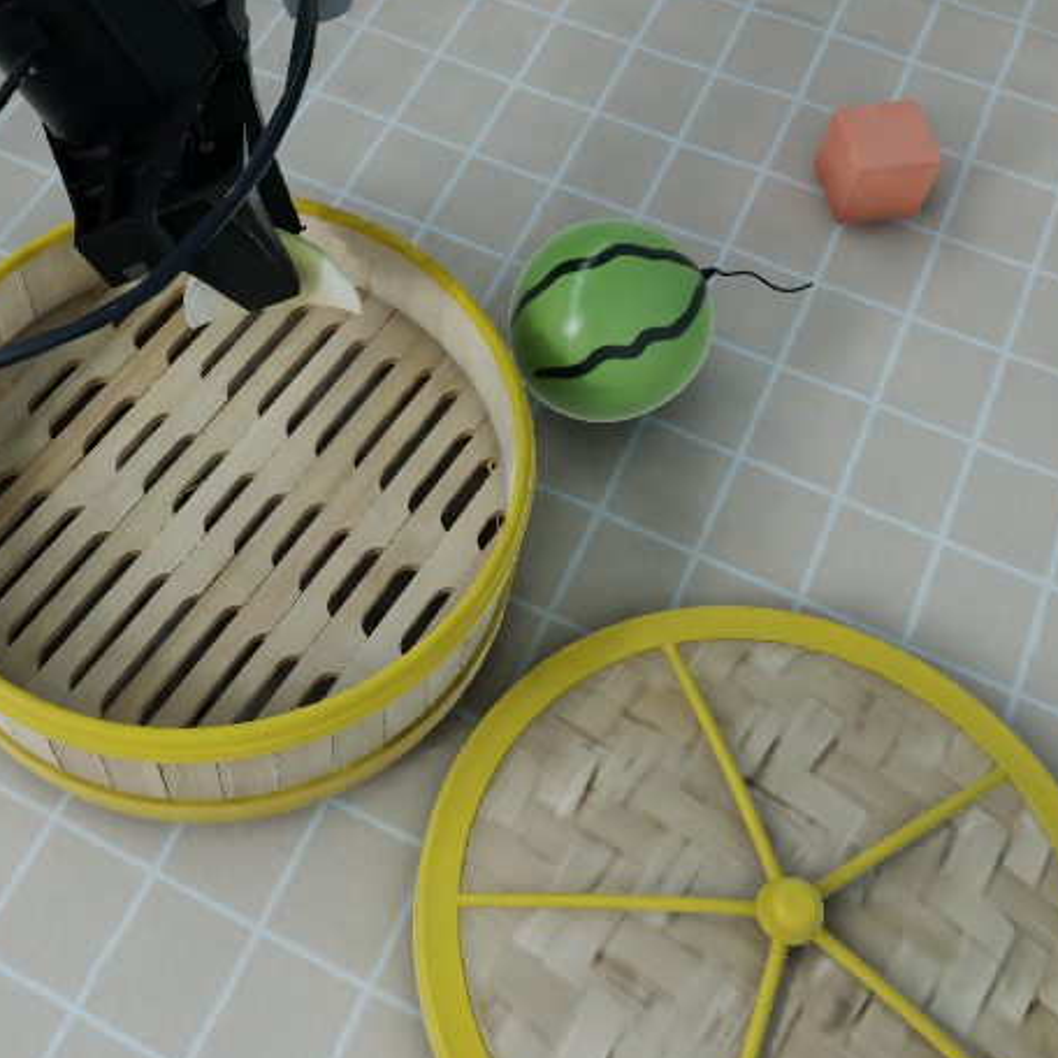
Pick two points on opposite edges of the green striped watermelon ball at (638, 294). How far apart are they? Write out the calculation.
Actual size ≈ 6.8 cm
Edges: (580, 222), (698, 369)
Apparent size = √((698 − 580)² + (369 − 222)²) = 189 px
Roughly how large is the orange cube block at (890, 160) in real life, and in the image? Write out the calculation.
Actual size ≈ 5.4 cm
Edges: (814, 168), (941, 155)
Apparent size = √((941 − 814)² + (168 − 155)²) = 128 px
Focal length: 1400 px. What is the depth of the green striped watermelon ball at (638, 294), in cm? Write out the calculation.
Distance from the camera = focal length × actual size / apparent size = 1400 × 6.8 / 189 = 50.4 cm
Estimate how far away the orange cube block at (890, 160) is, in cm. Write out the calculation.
Distance from the camera = focal length × actual size / apparent size = 1400 × 5.4 / 128 = 59.1 cm
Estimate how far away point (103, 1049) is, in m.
0.430
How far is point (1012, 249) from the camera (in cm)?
58.8
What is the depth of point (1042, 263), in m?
0.584
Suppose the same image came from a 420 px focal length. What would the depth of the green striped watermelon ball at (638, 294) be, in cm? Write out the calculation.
Distance from the camera = focal length × actual size / apparent size = 420 × 6.8 / 189 = 15.1 cm
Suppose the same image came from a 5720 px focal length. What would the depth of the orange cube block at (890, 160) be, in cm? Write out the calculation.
Distance from the camera = focal length × actual size / apparent size = 5720 × 5.4 / 128 = 241.3 cm
